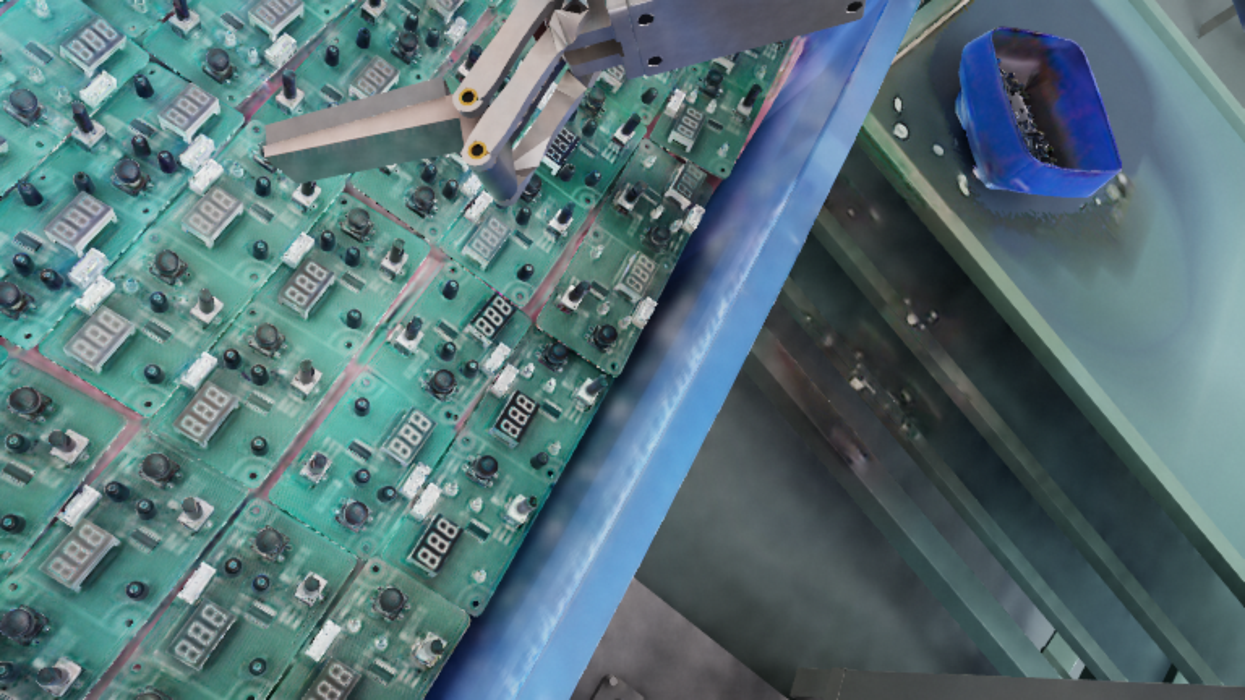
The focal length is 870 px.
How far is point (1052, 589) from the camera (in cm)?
105.4
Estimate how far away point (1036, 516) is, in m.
1.08
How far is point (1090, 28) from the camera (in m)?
1.02
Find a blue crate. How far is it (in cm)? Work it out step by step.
Position in the image: (1004, 156)
Edges: (1007, 27), (1055, 195)
Apparent span = √((1055 − 1007)² + (195 − 27)²) = 175 px
Real span ≈ 16.9 cm
Depth = focal length × real span / apparent span = 870 × 16.9 / 175 = 84.0 cm
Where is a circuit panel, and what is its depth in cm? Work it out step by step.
Position in the image: (357, 472)
Edges: (316, 530), (489, 288)
Apparent span = √((489 − 316)² + (530 − 288)²) = 297 px
Real span ≈ 13.8 cm
Depth = focal length × real span / apparent span = 870 × 13.8 / 297 = 40.4 cm
